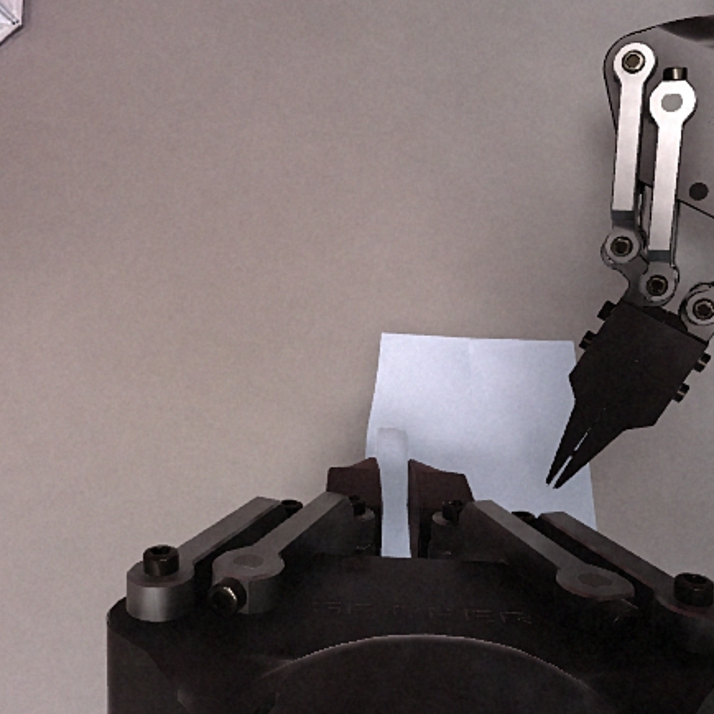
In this image, the depth of pixel (655,362) is roughly 8.6 in.
The distance from pixel (681,143) to pixel (115,681) is 6.8 in.
Comparing how far pixel (115,681) and pixel (599,361) are from the camera, the nearer is pixel (115,681).
